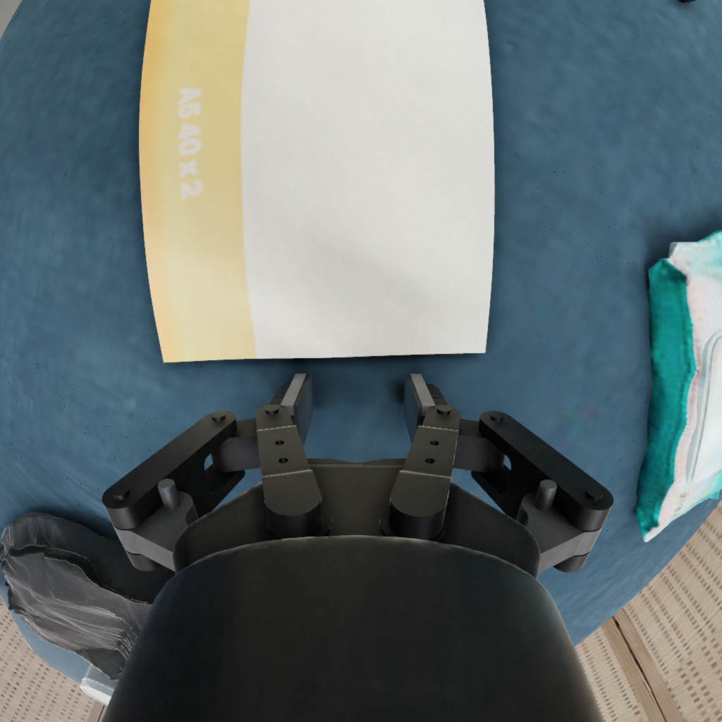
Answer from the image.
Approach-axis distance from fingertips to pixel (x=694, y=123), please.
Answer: Roughly 0.4 in ahead of the tips.
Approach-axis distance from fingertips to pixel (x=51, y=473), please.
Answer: Roughly 0.3 in ahead of the tips.
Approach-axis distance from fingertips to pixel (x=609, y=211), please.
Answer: Roughly 0.4 in ahead of the tips.
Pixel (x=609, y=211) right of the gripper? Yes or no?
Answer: Yes
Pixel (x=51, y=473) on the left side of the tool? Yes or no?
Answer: Yes
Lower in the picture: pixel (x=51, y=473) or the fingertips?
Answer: In the picture, pixel (x=51, y=473) appears lower than the fingertips.
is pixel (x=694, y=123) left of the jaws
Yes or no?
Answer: No
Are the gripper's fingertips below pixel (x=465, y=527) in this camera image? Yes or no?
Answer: No.
